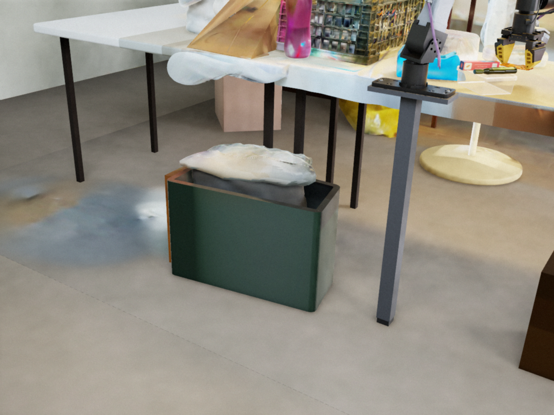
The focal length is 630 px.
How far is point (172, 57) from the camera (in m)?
2.077
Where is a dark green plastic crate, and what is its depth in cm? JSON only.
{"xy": [368, 53], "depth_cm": 188.4}
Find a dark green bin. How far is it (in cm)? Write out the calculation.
Position in the image: (210, 245)
Opposite edges: (169, 233), (335, 247)
Size in pixels = √((335 − 169)² + (247 − 233)²) = 167 px
Physical size ≈ 52.6 cm
Distance = focal length × physical size / size in pixels = 630 × 52.6 / 167 = 198.4 cm
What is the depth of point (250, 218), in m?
1.853
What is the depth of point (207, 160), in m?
1.909
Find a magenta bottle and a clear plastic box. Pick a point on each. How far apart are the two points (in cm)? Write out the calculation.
Magenta bottle: pixel (301, 14), depth ≈ 189.7 cm
Clear plastic box: pixel (507, 87), depth ≈ 161.6 cm
Offset across the image ≈ 58.7 cm
Depth offset = 189.7 − 161.6 = 28.1 cm
Straight-line distance = √(offset across the image² + depth offset²) = √(58.7² + 28.1²) = 65.1 cm
